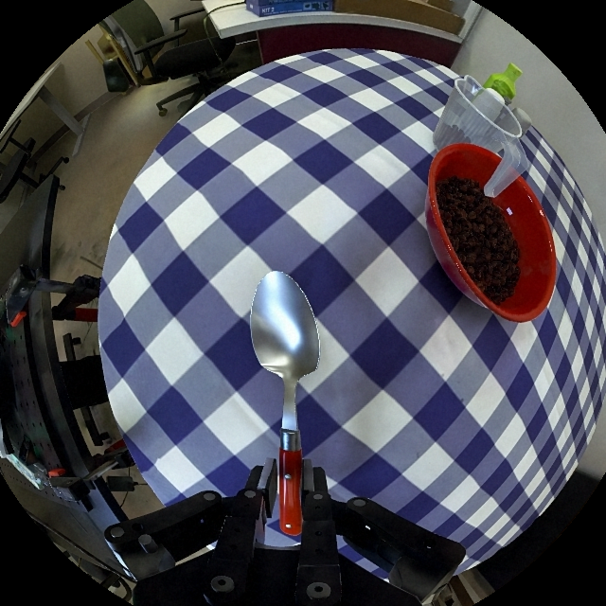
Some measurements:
What's the additional depth of the red bowl at <466, 164> compared with the clear container at <490, 124>?

Roughly 44 mm.

how far away is the spoon at <289, 337> from the camera in this shot

Roughly 139 mm.

Is it more than 300 mm from the camera to the desk chair at <177, 67>?

Yes.

What's the range from the camera to point <511, 285>?

Roughly 165 mm.

Can you measure the desk chair at <177, 67> to the red bowl at <466, 164>?

Roughly 1312 mm.

So how far is point <233, 133> from point <170, 435>?

Roughly 304 mm.

Looking at this photo, what's the depth of point <182, 438>?

Roughly 169 mm.

Please tell me the depth of point <233, 133> as seen from the camera.

Roughly 203 mm.

